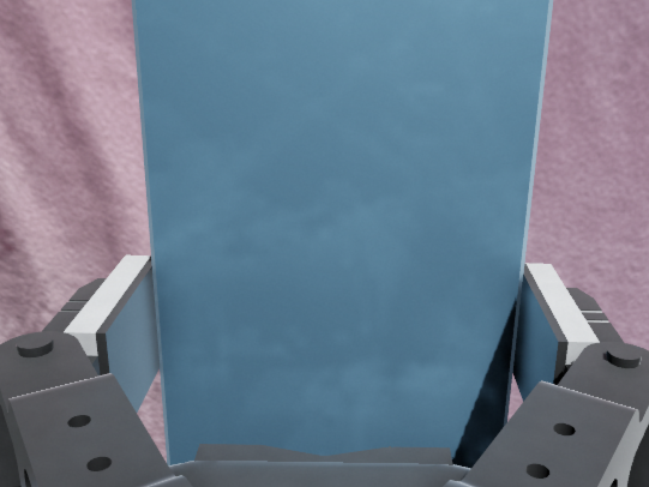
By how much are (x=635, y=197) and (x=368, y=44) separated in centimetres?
19.7

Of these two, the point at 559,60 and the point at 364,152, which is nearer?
the point at 364,152

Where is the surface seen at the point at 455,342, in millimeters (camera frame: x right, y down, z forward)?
(26, 20, 148)

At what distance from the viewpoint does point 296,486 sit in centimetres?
8.5

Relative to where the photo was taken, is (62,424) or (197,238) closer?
(62,424)

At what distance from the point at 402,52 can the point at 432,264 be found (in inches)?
1.58

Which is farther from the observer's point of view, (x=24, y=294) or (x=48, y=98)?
(x=24, y=294)

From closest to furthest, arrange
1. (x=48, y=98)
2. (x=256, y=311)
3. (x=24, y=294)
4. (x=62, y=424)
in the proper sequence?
1. (x=62, y=424)
2. (x=256, y=311)
3. (x=48, y=98)
4. (x=24, y=294)

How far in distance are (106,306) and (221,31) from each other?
0.165 ft

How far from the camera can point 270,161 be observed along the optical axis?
13.7 cm

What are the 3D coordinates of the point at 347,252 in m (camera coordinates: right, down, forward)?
(0.004, 0.002, 0.143)

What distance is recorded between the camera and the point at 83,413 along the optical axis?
0.09 m

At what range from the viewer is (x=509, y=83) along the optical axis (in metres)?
0.13

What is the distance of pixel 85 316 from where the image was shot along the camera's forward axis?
126mm

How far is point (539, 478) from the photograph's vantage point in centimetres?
7.9

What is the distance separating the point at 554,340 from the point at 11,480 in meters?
0.09

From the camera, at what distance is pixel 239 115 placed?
5.29 inches

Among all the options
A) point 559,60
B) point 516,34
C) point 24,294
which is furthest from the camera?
point 24,294

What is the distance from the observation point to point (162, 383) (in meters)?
0.15

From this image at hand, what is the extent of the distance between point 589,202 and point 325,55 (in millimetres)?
193

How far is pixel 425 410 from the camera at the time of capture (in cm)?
15.4

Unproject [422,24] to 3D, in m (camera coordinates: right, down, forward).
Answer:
(0.017, -0.037, 0.127)

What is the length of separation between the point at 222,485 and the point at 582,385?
5.1cm
